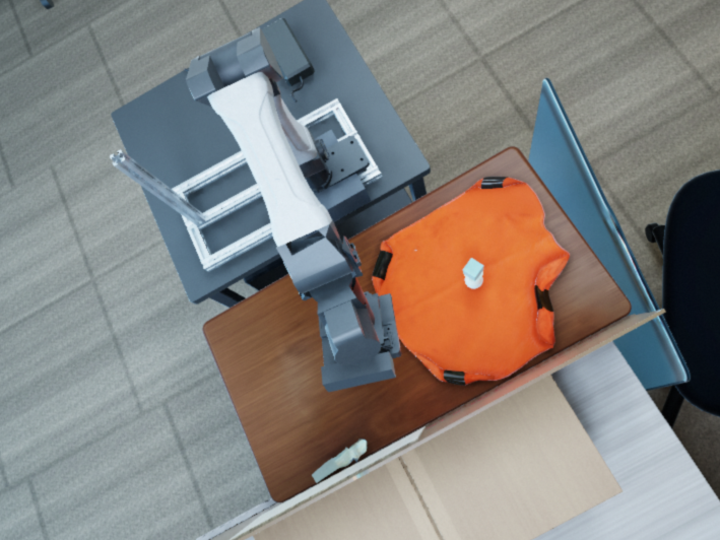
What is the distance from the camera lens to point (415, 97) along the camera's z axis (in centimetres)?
191.8

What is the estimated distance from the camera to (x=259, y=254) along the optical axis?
1116mm

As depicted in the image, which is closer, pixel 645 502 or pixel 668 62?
pixel 645 502

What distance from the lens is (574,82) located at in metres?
1.823

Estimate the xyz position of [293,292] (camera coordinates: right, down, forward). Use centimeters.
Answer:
(-11.5, 4.0, 100.9)

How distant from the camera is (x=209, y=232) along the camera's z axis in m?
1.150

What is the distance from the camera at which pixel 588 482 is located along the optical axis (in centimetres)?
77.6

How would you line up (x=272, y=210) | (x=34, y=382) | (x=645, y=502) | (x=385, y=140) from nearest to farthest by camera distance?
(x=272, y=210), (x=645, y=502), (x=385, y=140), (x=34, y=382)

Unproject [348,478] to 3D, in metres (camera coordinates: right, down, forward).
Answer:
(-0.015, 0.277, 0.763)

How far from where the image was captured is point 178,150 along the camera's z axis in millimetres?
1215

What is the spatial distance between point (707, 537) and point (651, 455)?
13.9cm

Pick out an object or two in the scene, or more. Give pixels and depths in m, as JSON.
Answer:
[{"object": "orange cloth", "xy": [455, 317], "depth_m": 0.939}]

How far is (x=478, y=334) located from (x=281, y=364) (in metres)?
0.332

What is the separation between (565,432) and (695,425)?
0.943 meters

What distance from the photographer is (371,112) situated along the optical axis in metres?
1.150

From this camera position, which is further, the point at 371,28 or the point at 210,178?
the point at 371,28

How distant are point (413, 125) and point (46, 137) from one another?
137.6 cm

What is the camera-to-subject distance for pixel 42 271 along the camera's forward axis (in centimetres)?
202.6
